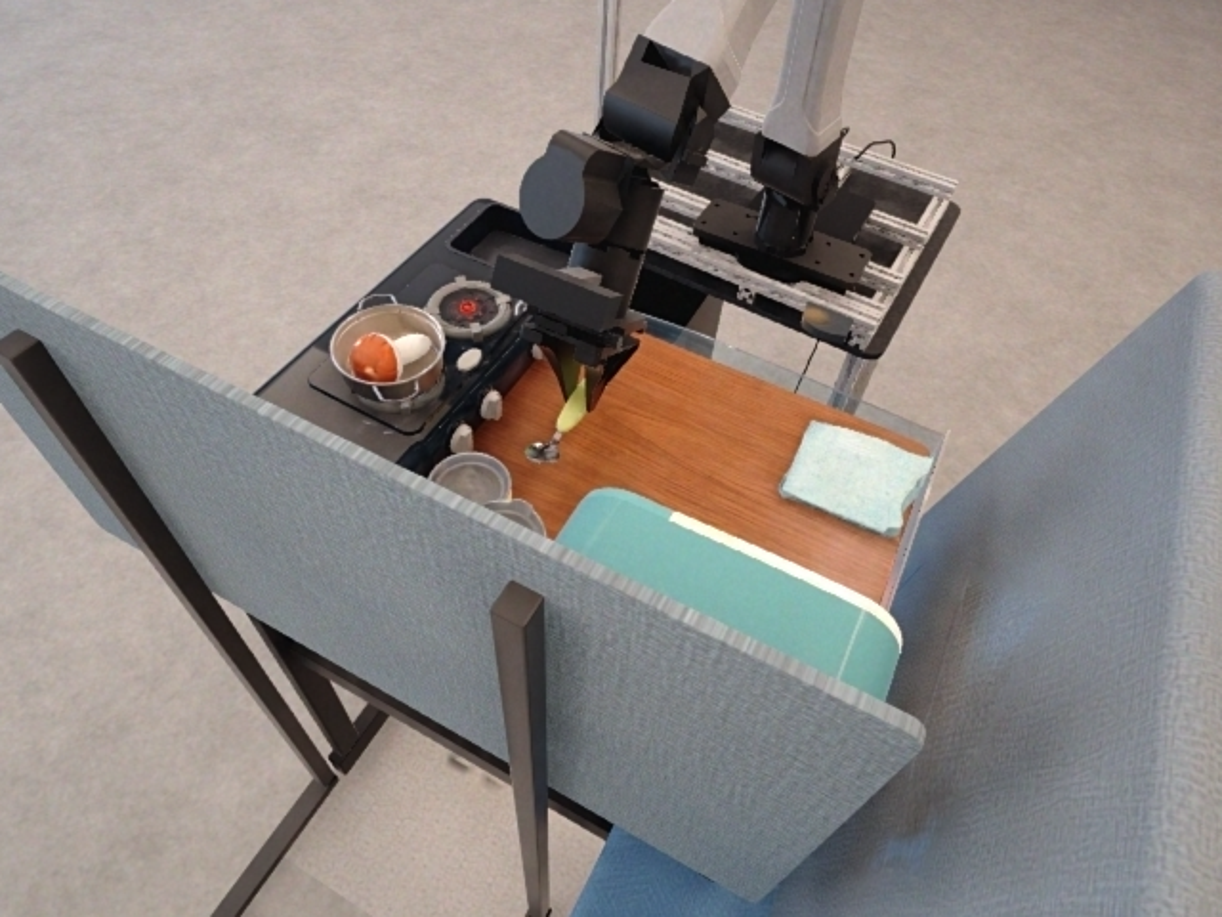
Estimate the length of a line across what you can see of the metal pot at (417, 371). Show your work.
Physical size ≈ 9.9 cm
Edges: (338, 326), (439, 377)
Apparent size = √((439 - 338)² + (377 - 326)²) = 113 px
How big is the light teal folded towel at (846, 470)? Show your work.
Physical size ≈ 11.2 cm
Edges: (798, 451), (916, 498)
Apparent size = √((916 - 798)² + (498 - 451)²) = 127 px
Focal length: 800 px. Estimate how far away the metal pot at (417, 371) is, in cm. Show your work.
Depth = focal length · physical size / apparent size = 800 · 9.9 / 113 = 70.1 cm
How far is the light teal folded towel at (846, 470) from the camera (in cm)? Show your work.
Depth = focal length · physical size / apparent size = 800 · 11.2 / 127 = 70.6 cm
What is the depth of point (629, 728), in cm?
49.1
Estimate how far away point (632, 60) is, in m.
0.581
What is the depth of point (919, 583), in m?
0.817
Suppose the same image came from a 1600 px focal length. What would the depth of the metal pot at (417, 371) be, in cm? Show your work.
Depth = focal length · physical size / apparent size = 1600 · 9.9 / 113 = 140.2 cm
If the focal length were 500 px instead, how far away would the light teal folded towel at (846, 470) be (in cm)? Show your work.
Depth = focal length · physical size / apparent size = 500 · 11.2 / 127 = 44.1 cm
